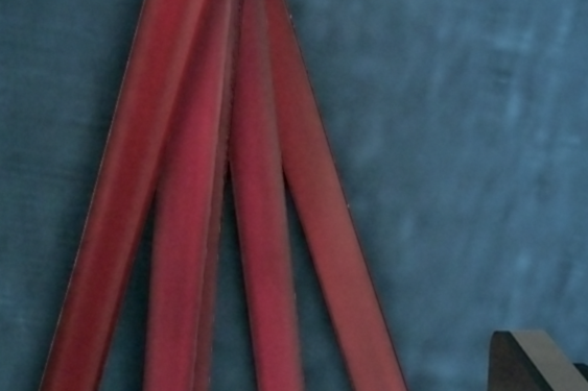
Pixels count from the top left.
Question: Figure out the distance from the fingertips to pixel (86, 260).
(A) 1.7 inches
(B) 0.5 inches
(C) 0.7 inches
(D) 1.1 inches
Answer: (A) 1.7 inches

Question: Figure out the distance from the fingertips to the folding fan located at (228, 46).
(A) 2.3 inches
(B) 1.4 inches
(C) 0.9 inches
Answer: (A) 2.3 inches

